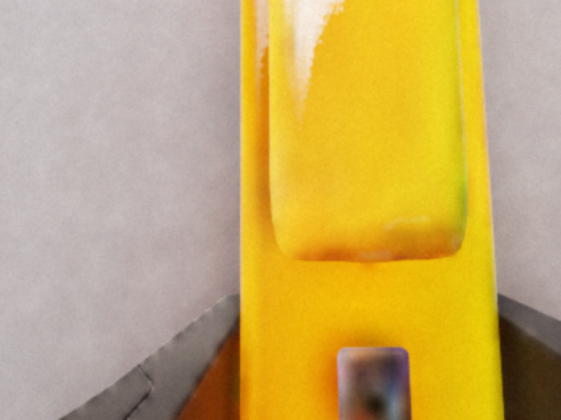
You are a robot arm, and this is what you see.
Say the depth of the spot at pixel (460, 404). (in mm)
82
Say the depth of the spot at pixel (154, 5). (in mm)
153
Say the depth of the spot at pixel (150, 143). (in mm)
147
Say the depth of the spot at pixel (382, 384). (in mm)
79
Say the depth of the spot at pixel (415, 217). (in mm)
82
